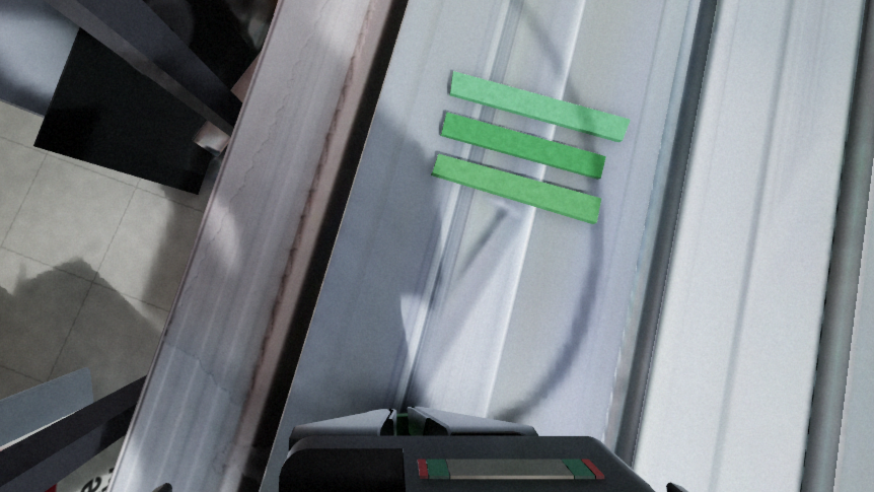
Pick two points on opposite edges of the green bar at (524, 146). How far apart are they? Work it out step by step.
True span ≈ 7.7 cm
Edges: (443, 123), (603, 168)
Span in the image = √((603 − 443)² + (168 − 123)²) = 166 px
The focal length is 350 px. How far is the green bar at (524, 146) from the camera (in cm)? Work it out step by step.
Depth = focal length × true span / span in the image = 350 × 7.7 / 166 = 16.2 cm
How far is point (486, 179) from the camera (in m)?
0.160
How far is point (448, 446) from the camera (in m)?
0.072
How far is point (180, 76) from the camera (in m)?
0.397
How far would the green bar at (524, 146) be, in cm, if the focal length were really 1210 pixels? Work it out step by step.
Depth = focal length × true span / span in the image = 1210 × 7.7 / 166 = 56.1 cm
